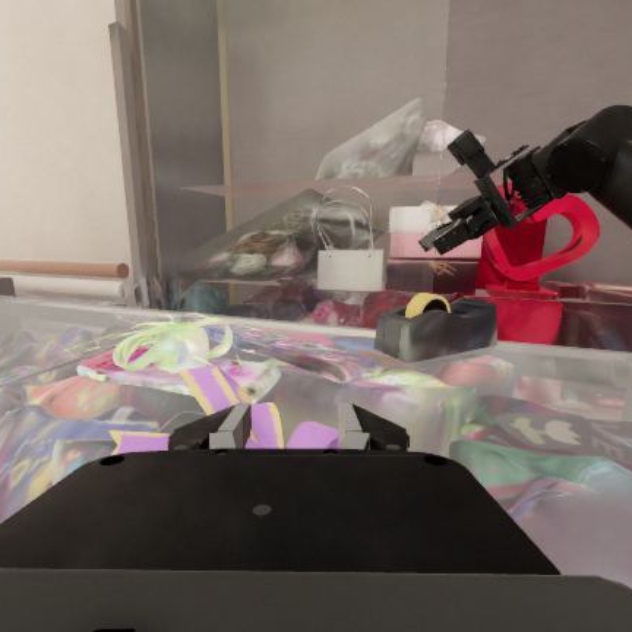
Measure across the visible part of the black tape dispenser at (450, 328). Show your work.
Physical span ≈ 15.0 cm
Edge pixels: (374, 338), (497, 322)
Span in the image = √((497 − 374)² + (338 − 322)²) = 124 px
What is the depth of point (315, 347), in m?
0.387
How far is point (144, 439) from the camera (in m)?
0.141
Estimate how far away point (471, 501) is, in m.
0.060
